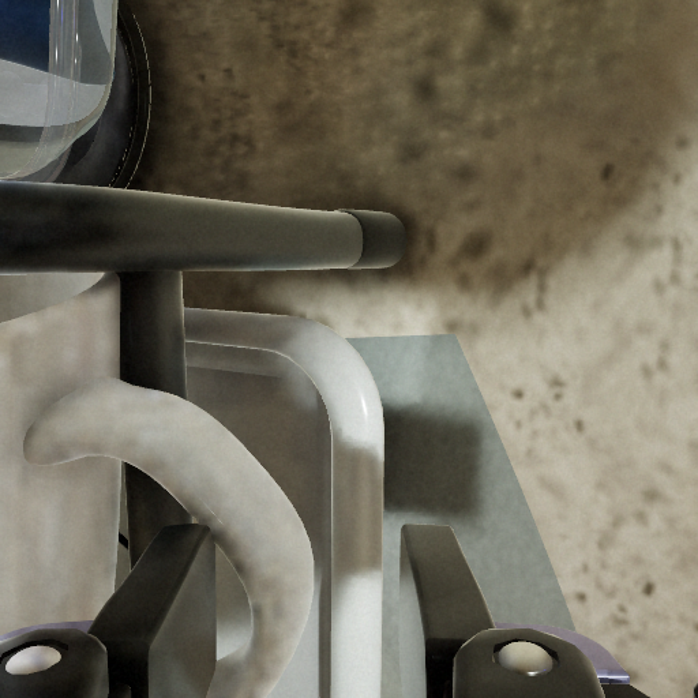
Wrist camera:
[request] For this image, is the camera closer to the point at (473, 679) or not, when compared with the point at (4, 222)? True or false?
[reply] True.
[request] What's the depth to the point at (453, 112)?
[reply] 190 millimetres.
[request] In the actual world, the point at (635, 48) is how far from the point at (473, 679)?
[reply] 153 millimetres.
